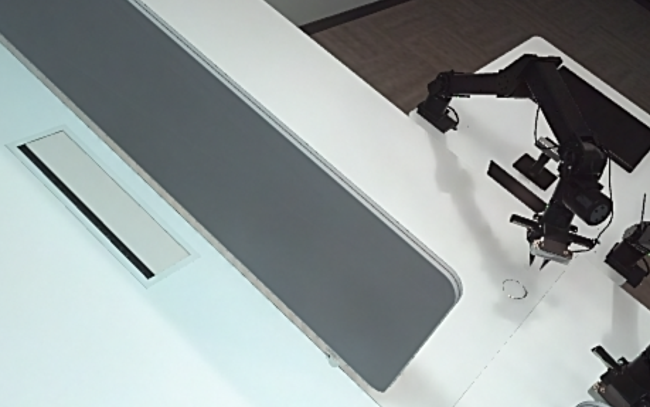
the cable hatch lid at (57, 153) distance to camera (feet) ... 4
farther target (the spot at pixel (347, 81), the spot at pixel (568, 315)) ... spot at pixel (347, 81)
which nearer the spot at pixel (213, 21) vs the spot at pixel (122, 34) ... spot at pixel (122, 34)
